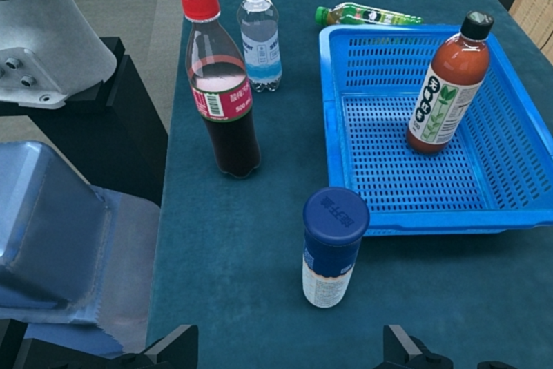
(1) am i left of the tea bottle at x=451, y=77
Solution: Yes.
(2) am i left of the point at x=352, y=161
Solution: Yes.
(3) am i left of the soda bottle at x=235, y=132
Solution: No.
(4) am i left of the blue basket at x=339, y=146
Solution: Yes.
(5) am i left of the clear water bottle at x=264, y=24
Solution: No.
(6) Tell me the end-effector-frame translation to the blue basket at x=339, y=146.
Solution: Right by 0.038 m; up by 0.141 m; forward by 0.209 m.
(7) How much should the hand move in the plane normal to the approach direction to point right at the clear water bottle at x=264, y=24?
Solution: Left by 0.060 m; up by 0.335 m.
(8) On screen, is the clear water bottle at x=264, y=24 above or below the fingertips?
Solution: Above.
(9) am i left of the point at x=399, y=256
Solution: Yes.
